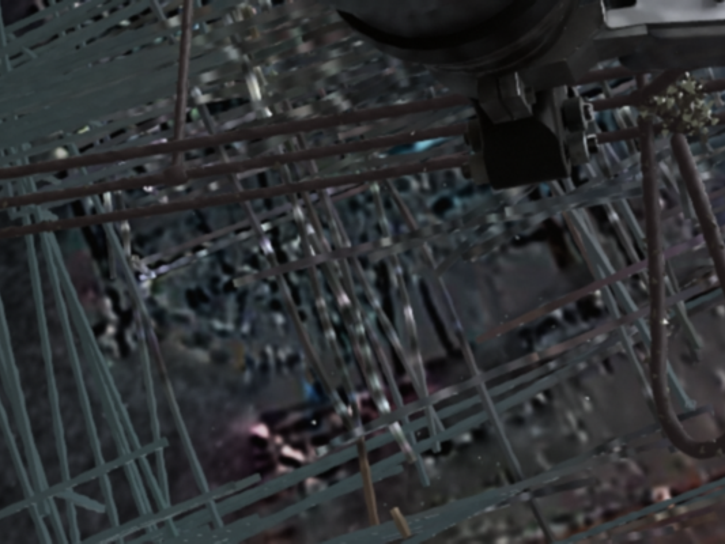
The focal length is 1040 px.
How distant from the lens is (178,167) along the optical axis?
16.96 inches

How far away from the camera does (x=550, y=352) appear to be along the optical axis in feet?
1.83

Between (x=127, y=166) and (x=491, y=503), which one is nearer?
(x=491, y=503)

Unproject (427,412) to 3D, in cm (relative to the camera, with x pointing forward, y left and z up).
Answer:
(67.3, -4.2, -9.1)

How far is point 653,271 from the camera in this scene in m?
0.38

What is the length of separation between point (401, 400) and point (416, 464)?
0.147ft

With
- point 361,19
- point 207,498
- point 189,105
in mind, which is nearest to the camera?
point 361,19

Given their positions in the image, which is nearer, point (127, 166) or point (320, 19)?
point (320, 19)

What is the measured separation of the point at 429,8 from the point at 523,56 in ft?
0.18

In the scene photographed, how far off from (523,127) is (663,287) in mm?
103

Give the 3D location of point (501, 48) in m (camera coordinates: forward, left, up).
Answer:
(0.255, -0.034, 0.055)

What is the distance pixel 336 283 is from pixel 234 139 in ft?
0.56

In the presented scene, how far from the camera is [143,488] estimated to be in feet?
2.42

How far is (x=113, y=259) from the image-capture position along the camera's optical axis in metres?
0.79

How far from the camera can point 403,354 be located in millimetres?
694

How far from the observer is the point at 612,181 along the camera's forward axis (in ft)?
1.74

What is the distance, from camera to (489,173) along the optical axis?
12.75 inches
